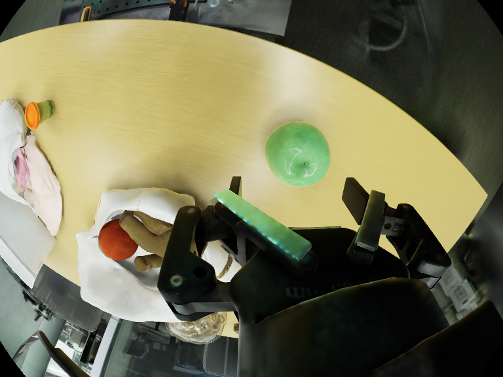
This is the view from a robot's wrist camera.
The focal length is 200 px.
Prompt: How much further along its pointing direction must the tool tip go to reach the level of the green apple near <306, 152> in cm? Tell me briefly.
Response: 4.6 cm or so.

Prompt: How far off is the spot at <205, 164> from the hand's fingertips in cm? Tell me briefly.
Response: Around 16.5 cm to the spot at <205, 164>.

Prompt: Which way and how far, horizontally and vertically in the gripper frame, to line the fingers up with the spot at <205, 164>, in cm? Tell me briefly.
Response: The gripper should go 10.6 cm left and 3.6 cm down.

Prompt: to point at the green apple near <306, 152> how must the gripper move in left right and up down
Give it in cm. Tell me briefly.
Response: The move is 2.1 cm right and 1.0 cm up.

